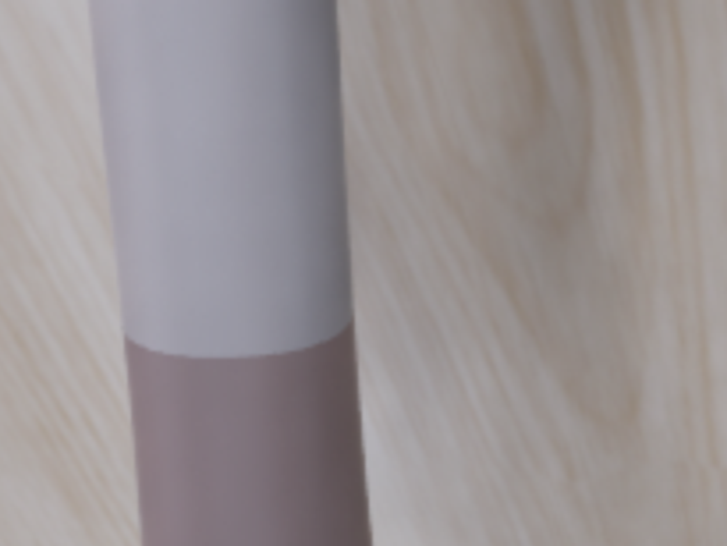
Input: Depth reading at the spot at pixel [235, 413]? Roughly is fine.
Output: The spot at pixel [235, 413] has a depth from the camera of 6 cm.
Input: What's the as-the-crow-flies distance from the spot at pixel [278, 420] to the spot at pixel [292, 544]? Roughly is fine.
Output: The distance separating the spot at pixel [278, 420] and the spot at pixel [292, 544] is roughly 1 cm.
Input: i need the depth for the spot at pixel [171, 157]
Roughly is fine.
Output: Seen from the camera, the spot at pixel [171, 157] lies at a depth of 6 cm.
